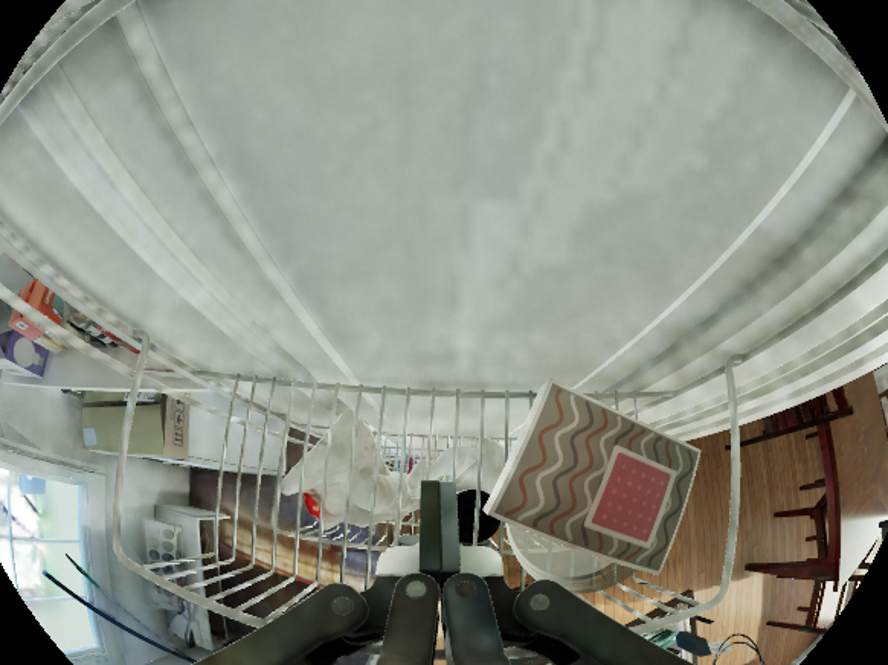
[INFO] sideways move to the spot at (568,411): 2 in right
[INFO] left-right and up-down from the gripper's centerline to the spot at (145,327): 6 in left; 2 in up
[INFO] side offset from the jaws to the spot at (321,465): 4 in left
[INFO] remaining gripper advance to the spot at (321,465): 4 in
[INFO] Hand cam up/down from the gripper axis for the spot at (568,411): Up
